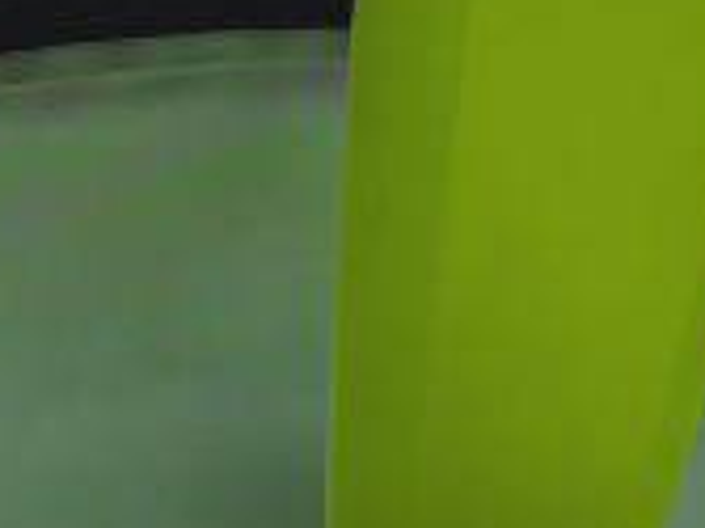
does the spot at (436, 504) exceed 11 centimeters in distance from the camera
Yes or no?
No
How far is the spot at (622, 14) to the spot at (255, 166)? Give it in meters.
0.034 meters
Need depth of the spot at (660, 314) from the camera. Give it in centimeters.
7.4 centimeters
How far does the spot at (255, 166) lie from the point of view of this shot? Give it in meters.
0.095 meters
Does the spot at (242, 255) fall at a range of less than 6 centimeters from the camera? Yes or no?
No
